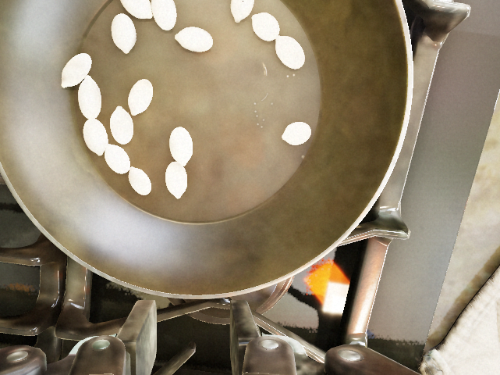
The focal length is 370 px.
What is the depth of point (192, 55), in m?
0.20
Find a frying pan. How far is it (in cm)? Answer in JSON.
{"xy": [232, 229], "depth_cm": 22.2}
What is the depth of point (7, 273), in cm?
29.7
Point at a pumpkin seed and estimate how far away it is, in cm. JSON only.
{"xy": [177, 150], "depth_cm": 21.3}
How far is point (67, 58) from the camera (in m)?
0.20
